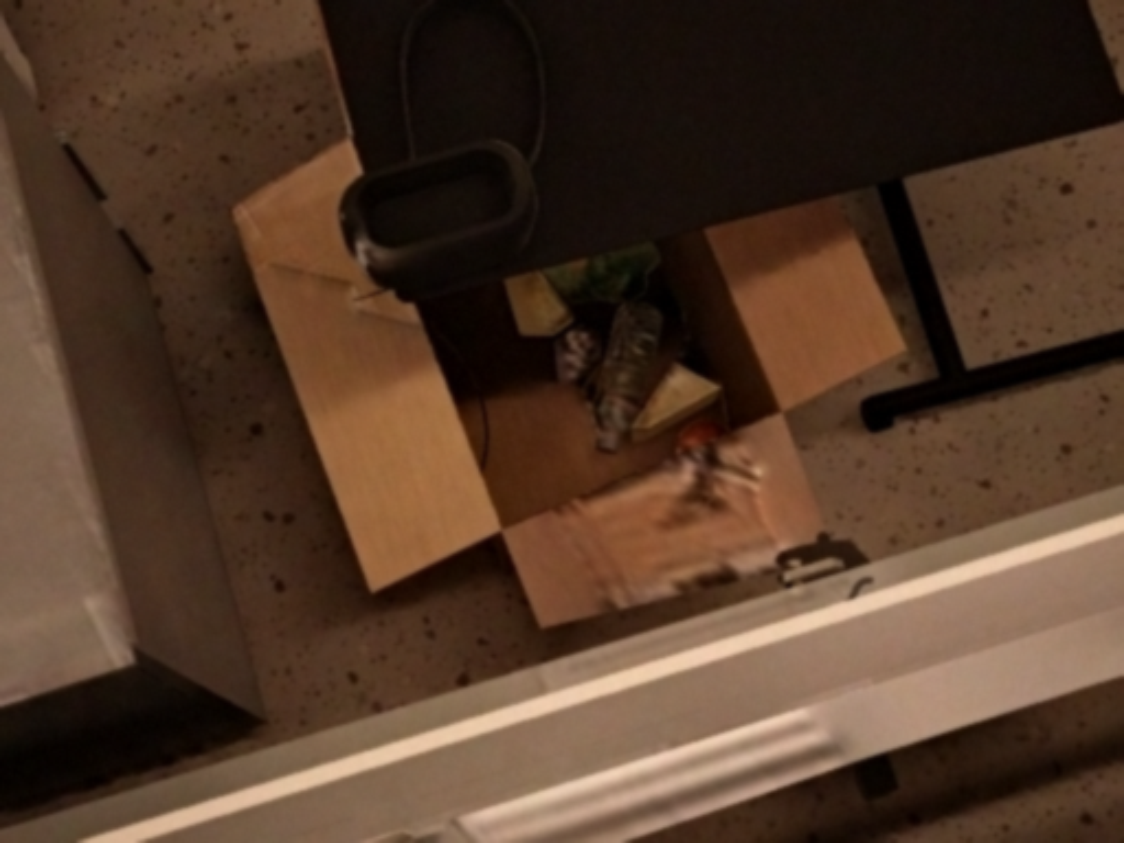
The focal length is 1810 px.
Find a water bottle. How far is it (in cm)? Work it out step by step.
Position in the image: (635, 317)
Edges: (605, 451), (642, 303)
Size in pixels = √((642 − 605)² + (451 − 303)²) = 153 px
Physical size ≈ 19.7 cm
Depth = focal length × physical size ÷ size in pixels = 1810 × 19.7 ÷ 153 = 233.1 cm
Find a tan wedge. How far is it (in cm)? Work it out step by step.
Position in the image: (536, 293)
Edges: (513, 311), (559, 298)
Size in pixels = √((559 − 513)² + (311 − 298)²) = 48 px
Physical size ≈ 6.2 cm
Depth = focal length × physical size ÷ size in pixels = 1810 × 6.2 ÷ 48 = 233.8 cm
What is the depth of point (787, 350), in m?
1.999
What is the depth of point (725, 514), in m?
2.012
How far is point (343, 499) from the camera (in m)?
2.061
